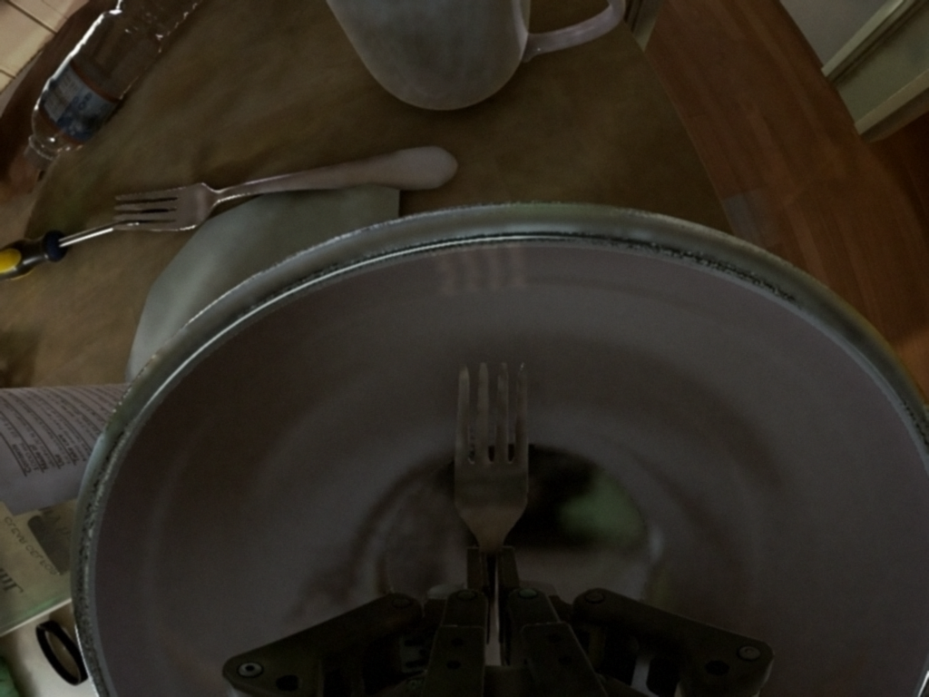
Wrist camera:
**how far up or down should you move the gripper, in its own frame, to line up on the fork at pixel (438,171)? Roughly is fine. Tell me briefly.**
Move 17 centimetres up.

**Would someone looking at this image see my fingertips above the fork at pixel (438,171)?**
No.

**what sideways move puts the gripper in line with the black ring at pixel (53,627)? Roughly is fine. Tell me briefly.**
About 35 centimetres to the left, I think.

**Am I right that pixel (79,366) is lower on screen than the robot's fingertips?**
No.

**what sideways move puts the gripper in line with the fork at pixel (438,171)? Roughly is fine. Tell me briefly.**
About 2 centimetres to the left, I think.

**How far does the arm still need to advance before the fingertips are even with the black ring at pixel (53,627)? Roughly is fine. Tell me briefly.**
Something like 7 centimetres.

